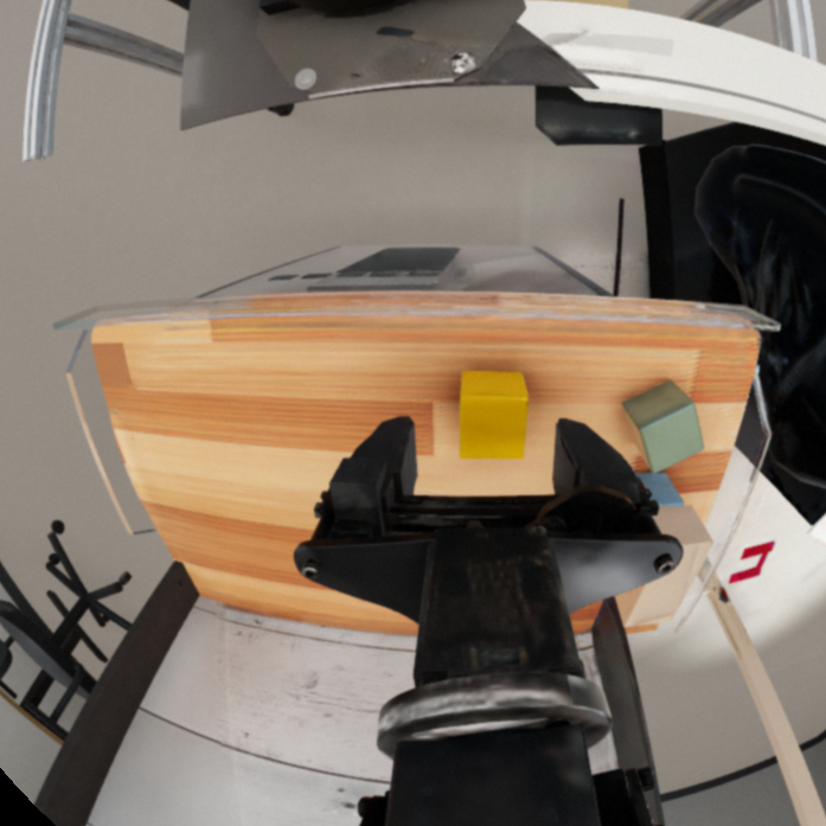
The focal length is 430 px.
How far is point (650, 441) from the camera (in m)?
0.179
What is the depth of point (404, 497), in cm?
11.9
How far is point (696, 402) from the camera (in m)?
0.204
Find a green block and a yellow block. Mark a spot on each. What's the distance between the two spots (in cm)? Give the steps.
Green block: at (676, 424), depth ~ 17.6 cm
Yellow block: at (503, 430), depth ~ 17.8 cm
Offset in the image plane ~ 7.9 cm
Depth offset = 17.8 - 17.6 = 0.2 cm
Straight-line distance = sqrt(offset in the image plane**2 + depth offset**2) = sqrt(7.9**2 + 0.2**2) = 7.9 cm
